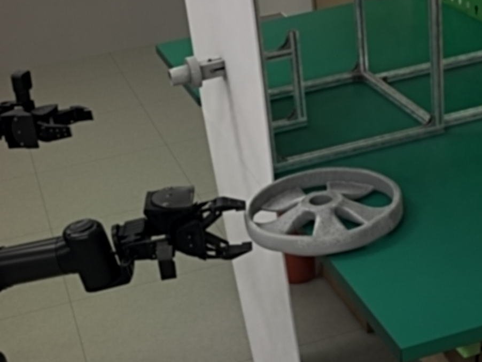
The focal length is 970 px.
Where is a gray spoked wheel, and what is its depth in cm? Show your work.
Position in the image: (323, 203)
Opposite edges: (245, 224), (401, 198)
Apparent size = √((401 - 245)² + (224 - 198)²) = 158 px
Real size ≈ 28.6 cm
Depth = focal length × real size / apparent size = 970 × 28.6 / 158 = 175.6 cm
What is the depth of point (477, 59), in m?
2.455
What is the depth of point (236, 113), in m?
2.087
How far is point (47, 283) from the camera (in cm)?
343.6
